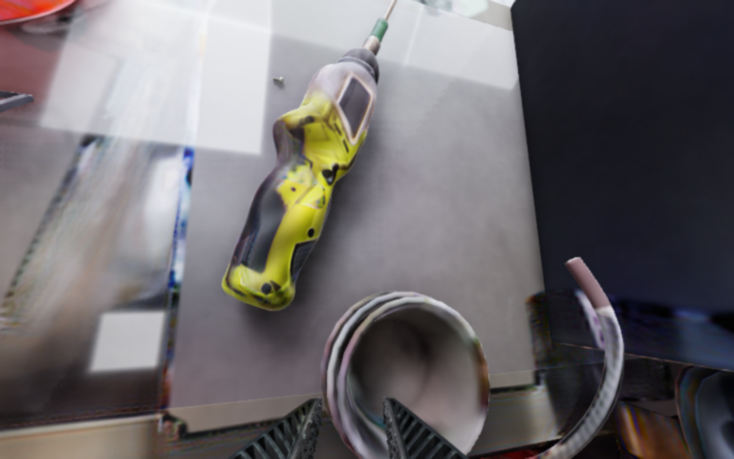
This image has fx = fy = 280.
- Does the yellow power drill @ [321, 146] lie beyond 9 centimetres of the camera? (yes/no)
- yes
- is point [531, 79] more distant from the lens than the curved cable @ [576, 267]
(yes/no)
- yes
